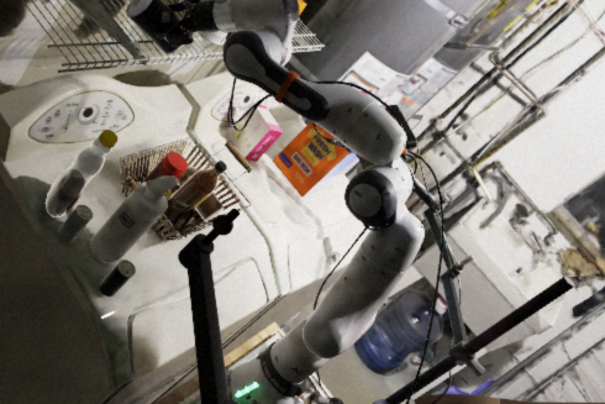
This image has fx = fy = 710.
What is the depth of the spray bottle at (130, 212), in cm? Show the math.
Physical size ≈ 8.0 cm
Opposite edges: (121, 204), (148, 228)
Size in the image = √((148 - 121)² + (228 - 204)²) = 36 px
Depth = focal length · physical size / size in the image = 710 · 8.0 / 36 = 157.8 cm
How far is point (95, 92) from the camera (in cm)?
175.9
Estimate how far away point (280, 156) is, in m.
2.353
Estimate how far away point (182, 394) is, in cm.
169.1
